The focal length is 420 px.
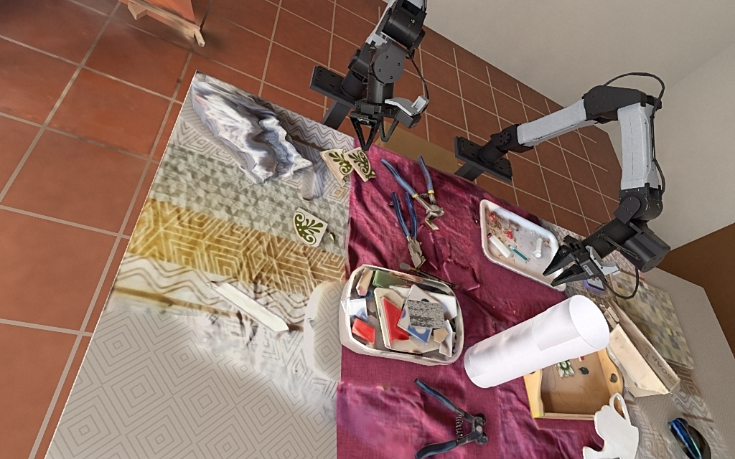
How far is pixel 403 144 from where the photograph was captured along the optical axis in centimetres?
163.4

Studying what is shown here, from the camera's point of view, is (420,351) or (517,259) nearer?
(420,351)

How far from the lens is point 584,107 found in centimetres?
97.7

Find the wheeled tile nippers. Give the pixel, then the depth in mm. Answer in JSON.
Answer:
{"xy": [479, 434], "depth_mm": 791}

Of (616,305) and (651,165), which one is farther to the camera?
(616,305)

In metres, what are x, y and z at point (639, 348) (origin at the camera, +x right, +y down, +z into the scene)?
(0.700, 0.306, 1.093)

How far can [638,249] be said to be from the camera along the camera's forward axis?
88.2 cm

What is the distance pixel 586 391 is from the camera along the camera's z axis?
1008mm

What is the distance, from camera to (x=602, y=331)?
0.714 m

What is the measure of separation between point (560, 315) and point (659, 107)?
56.1cm

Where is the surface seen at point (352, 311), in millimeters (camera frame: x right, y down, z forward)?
(-27, 146, 753)

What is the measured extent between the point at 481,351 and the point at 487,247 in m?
0.319

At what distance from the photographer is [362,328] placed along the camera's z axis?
2.435ft

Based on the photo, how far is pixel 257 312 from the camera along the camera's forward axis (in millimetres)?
713

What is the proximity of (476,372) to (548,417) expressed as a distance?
0.217 metres

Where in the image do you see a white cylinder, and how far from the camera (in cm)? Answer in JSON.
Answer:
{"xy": [586, 326], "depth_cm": 74.0}

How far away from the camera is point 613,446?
0.951 m

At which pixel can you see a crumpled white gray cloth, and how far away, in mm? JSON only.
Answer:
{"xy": [258, 144], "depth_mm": 848}

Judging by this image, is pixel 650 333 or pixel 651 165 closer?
pixel 651 165

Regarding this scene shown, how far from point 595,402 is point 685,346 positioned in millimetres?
545
